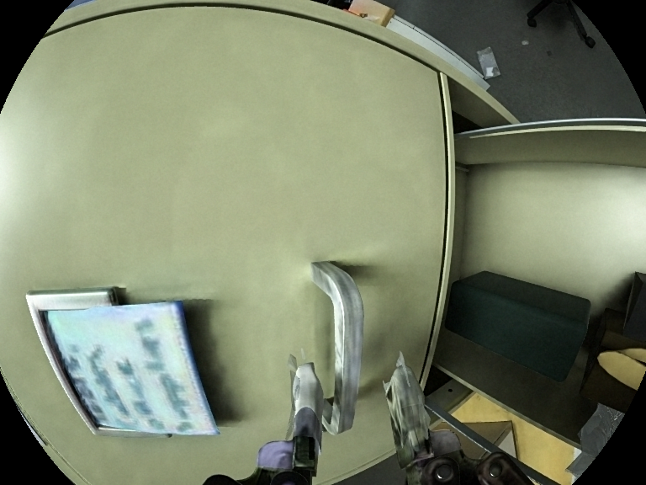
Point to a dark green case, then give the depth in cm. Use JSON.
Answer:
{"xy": [558, 336], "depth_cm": 17.1}

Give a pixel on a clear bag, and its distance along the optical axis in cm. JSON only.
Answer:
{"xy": [493, 70], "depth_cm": 97.2}

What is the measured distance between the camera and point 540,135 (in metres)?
0.163

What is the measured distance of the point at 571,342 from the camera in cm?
15.2

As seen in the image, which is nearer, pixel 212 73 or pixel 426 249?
pixel 212 73

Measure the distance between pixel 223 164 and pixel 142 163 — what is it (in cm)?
3.3

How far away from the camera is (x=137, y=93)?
61mm

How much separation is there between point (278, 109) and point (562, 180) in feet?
1.369

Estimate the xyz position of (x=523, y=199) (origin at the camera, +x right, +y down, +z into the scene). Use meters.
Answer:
(0.340, -0.072, 0.302)

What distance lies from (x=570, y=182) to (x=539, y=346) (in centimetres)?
24.8

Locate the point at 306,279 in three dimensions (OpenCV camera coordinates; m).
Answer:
(-0.007, 0.016, 0.106)

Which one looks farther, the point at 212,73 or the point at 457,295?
the point at 457,295

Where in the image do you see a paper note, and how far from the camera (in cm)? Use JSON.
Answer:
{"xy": [115, 349], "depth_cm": 6.6}

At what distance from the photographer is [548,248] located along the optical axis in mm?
266

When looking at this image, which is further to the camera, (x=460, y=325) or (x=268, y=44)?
(x=460, y=325)

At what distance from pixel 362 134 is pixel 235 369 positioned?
12.8 cm

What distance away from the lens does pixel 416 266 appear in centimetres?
13.7

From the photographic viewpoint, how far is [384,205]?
4.69 inches

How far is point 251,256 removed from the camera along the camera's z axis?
9.4 cm

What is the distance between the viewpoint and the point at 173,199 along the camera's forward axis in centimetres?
7.7
